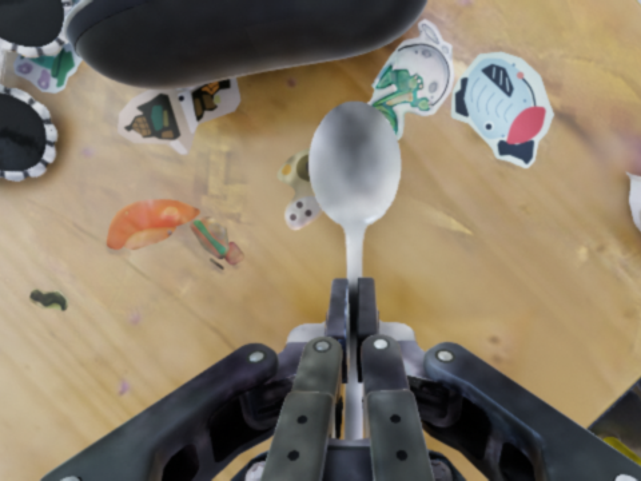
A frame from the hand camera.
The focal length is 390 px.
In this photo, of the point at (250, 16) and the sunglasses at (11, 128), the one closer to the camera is the point at (250, 16).
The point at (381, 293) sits 20.8 centimeters from the camera.
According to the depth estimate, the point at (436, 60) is 20.2 centimeters from the camera.
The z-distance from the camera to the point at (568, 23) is 19.4 centimeters.
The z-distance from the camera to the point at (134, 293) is 22.3 centimeters.
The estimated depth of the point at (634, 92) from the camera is 19.1 centimeters.
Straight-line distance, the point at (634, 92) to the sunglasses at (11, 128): 32.6 centimeters.
